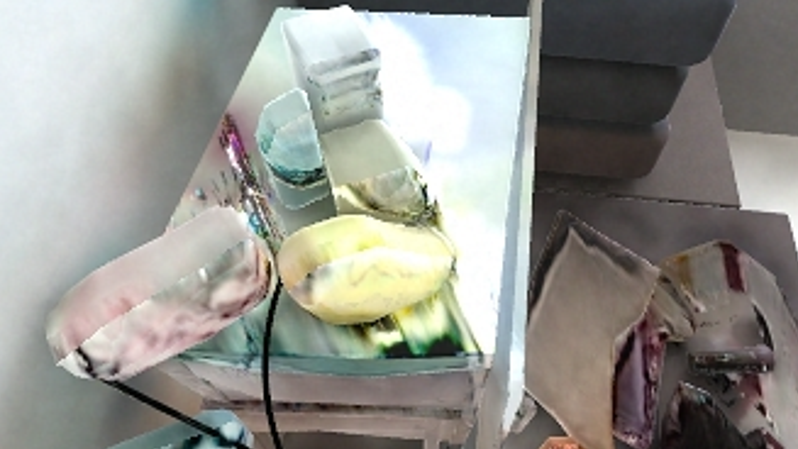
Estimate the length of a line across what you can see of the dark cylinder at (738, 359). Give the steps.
True size ≈ 11.5 cm
Edge pixels: (685, 359), (776, 359)
Size in the image = 776 − 685 = 91 px
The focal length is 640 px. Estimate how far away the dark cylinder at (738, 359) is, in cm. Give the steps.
Depth = focal length × true size ÷ size in the image = 640 × 11.5 ÷ 91 = 80.9 cm
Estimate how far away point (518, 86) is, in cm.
52.7
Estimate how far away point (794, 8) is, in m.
1.33
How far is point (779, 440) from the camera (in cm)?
79.9
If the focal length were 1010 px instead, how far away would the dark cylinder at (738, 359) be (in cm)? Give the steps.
Depth = focal length × true size ÷ size in the image = 1010 × 11.5 ÷ 91 = 127.6 cm
